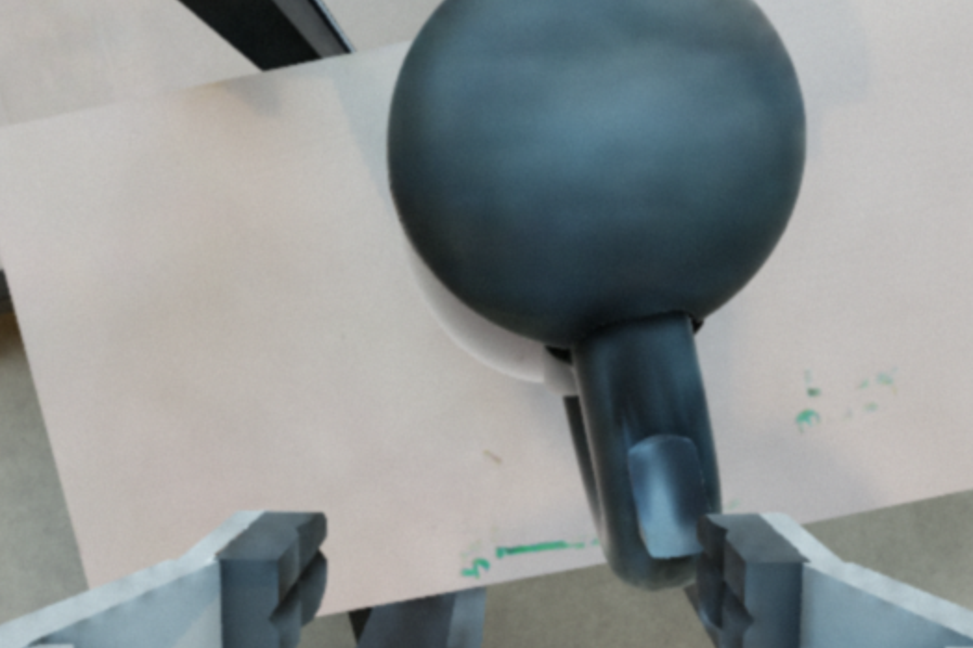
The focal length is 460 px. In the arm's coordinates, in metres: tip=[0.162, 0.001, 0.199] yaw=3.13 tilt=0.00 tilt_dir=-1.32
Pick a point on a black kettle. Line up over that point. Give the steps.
Black kettle: pixel (539, 166)
Where the gripper would land: (512, 376)
Error right in the image ≈ 0.005 m
Error up in the image ≈ 0.076 m
Image right, in the arm's axes = (cos(yaw), sin(yaw)) = (cos(3.13), sin(3.13)) = (-1.000, 0.012)
Image up, in the arm's axes = (-sin(yaw), cos(yaw)) = (-0.012, -1.000)
Move = error right × image right + error up × image up = 0.005 × (-1.000, 0.012) + 0.076 × (-0.012, -1.000) = (-0.006, -0.076) m
Target = tip + move = (0.162, 0.001) + (-0.006, -0.076) = (0.156, -0.075) m
Length of the move = √((-0.006)² + (-0.076)²) = 0.076 m
Lined up before moving (within 0.02 m)? 0.076 ≥ 0.02, so no
